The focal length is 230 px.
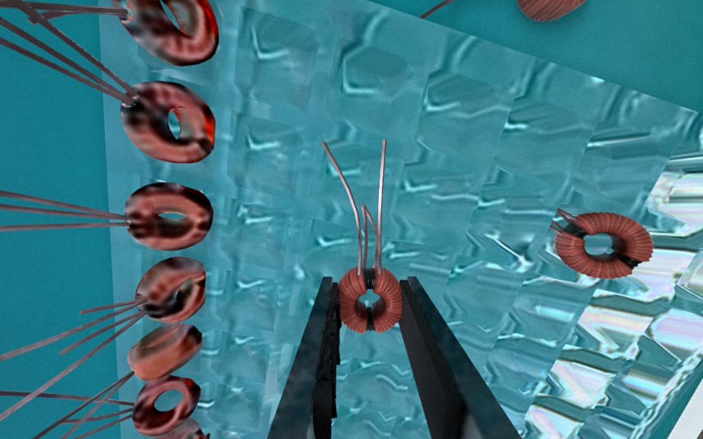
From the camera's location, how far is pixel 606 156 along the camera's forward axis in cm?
9.9

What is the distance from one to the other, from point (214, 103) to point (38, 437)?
123 millimetres

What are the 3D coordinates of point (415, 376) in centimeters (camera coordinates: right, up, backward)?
(1.9, -4.8, -6.9)

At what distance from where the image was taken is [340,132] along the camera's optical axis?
0.09 m

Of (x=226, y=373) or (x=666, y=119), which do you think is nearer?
(x=666, y=119)

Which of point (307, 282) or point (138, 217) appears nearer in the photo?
point (138, 217)

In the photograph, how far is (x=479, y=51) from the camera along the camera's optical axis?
0.08m

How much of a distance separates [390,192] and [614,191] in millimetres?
98

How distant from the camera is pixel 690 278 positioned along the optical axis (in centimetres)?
11.3

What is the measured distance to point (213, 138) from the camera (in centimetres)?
8.9

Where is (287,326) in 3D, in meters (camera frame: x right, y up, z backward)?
(-0.031, -0.052, -0.110)

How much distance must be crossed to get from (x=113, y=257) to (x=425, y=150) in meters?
0.14

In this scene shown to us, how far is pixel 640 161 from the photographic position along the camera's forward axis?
92 mm

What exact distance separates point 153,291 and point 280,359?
0.07 metres

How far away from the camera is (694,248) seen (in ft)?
0.32

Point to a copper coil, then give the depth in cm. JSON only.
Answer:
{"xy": [390, 289], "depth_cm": 8.5}

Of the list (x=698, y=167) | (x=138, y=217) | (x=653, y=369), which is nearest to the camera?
(x=138, y=217)

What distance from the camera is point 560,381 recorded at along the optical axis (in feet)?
0.40
